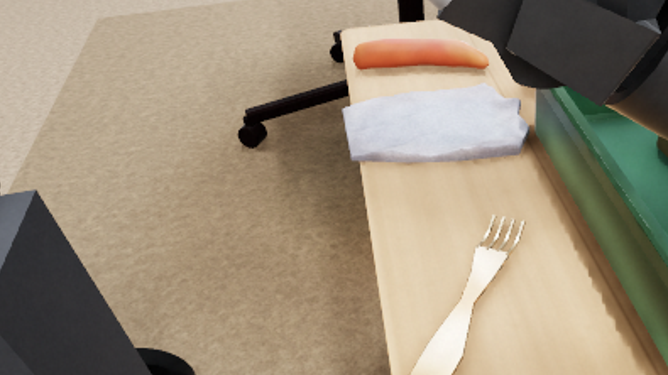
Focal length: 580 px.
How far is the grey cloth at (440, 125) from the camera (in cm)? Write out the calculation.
Physical span ≈ 15.0 cm
Edges: (346, 137), (520, 116)
Apparent span = √((520 − 346)² + (137 − 116)²) = 175 px
Depth = focal length × physical span / apparent span = 580 × 15.0 / 175 = 49.7 cm
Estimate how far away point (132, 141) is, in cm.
140.7
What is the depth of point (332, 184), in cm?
123.1
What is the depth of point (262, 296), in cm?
100.3
